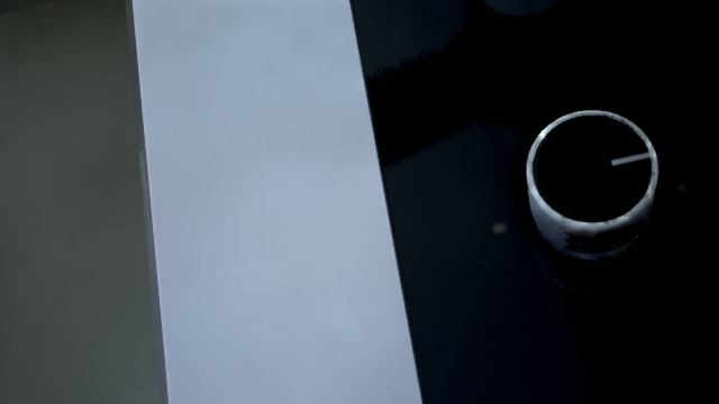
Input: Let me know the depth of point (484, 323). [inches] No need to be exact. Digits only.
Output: 13
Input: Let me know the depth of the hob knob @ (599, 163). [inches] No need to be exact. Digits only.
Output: 12
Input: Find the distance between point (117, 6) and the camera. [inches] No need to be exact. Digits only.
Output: 60
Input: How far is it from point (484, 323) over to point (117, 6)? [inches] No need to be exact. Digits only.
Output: 51
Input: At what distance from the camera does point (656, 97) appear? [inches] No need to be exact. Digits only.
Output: 13
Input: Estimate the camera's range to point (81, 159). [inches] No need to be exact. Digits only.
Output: 56
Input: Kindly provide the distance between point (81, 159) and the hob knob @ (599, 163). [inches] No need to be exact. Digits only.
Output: 48
